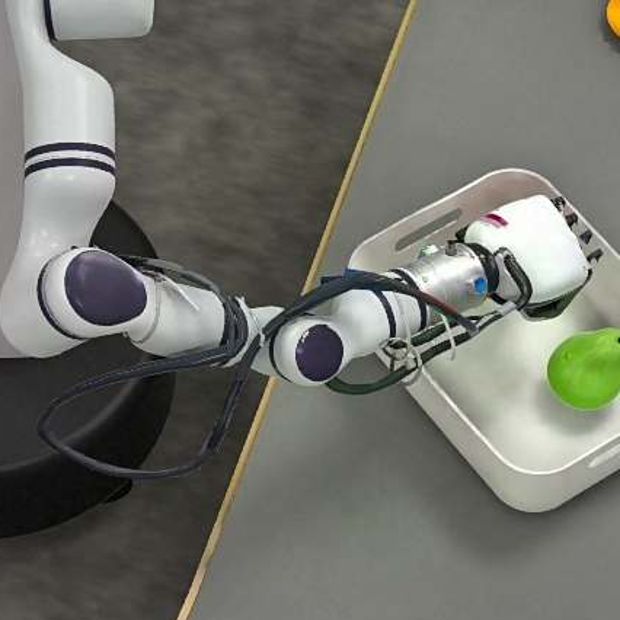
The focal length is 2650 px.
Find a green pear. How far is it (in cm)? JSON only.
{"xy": [579, 382], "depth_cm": 234.6}
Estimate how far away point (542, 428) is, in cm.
238.1
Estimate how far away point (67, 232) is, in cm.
206.4
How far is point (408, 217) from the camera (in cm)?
239.4
